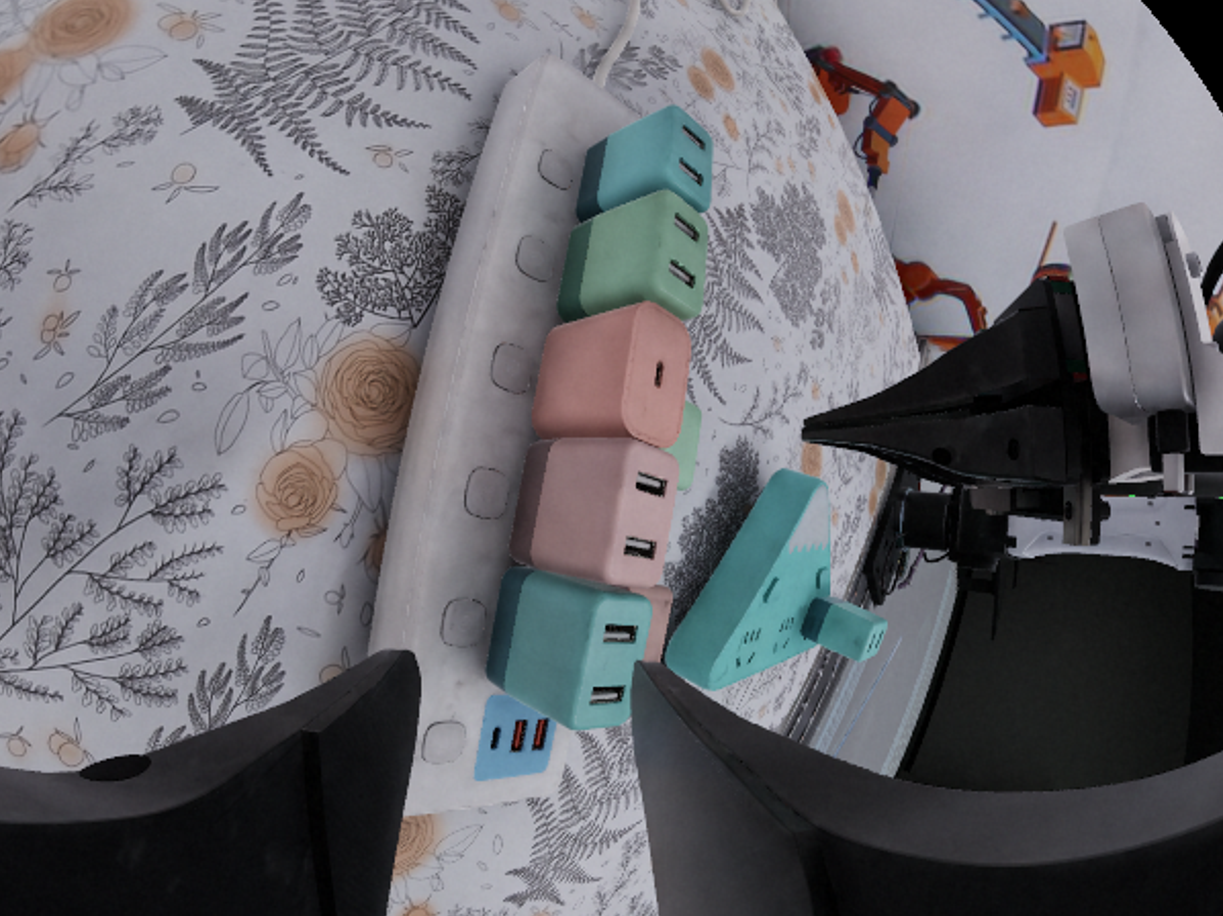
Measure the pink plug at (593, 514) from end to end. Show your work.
Actual span ≈ 4.0 cm
Edge pixels: (582, 578), (607, 437)
Span in the image = √((607 - 582)² + (578 - 437)²) = 143 px
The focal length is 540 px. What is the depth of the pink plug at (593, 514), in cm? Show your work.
Depth = focal length × actual span / span in the image = 540 × 4.0 / 143 = 15.1 cm
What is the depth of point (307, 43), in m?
0.139
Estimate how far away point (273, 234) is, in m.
0.148
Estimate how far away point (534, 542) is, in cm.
16.4
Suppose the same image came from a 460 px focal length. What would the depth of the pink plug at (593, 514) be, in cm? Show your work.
Depth = focal length × actual span / span in the image = 460 × 4.0 / 143 = 12.9 cm
